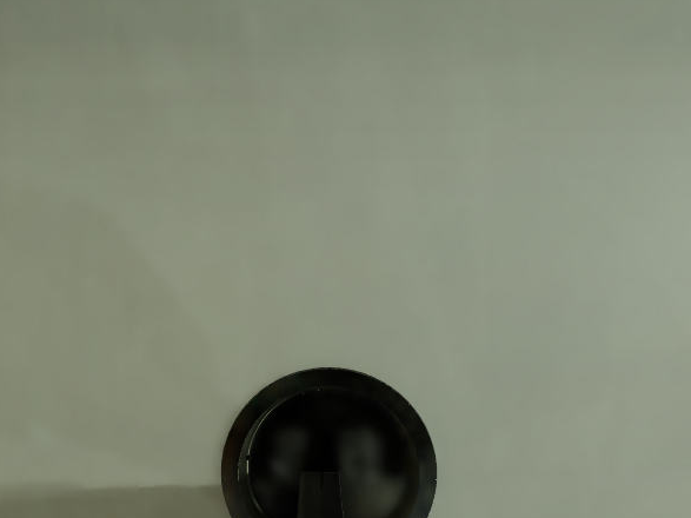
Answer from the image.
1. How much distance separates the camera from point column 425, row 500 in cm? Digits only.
13.8
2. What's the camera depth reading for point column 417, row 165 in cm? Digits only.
13.5
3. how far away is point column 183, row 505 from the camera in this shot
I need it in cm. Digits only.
13.6
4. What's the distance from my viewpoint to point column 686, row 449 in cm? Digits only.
14.2
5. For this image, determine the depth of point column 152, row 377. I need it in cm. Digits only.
13.4
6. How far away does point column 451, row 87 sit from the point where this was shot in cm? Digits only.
13.5
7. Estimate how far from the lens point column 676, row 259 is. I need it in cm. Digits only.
14.0
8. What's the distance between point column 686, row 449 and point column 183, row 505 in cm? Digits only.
14.5
